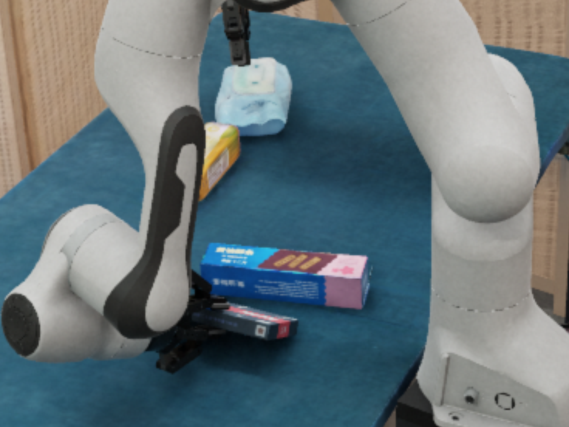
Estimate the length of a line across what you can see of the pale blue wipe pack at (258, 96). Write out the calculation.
Physical size ~ 11.7 cm
Edges: (218, 96), (290, 96)
Size in the image = 290 - 218 = 72 px
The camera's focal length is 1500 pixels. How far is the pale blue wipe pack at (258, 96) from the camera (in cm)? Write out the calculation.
Depth = focal length * physical size / size in the image = 1500 * 11.7 / 72 = 243.8 cm
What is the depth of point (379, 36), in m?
1.536
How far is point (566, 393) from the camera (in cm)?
165.1
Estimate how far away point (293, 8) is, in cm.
322.2
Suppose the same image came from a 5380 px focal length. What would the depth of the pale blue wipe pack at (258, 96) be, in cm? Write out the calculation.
Depth = focal length * physical size / size in the image = 5380 * 11.7 / 72 = 874.2 cm
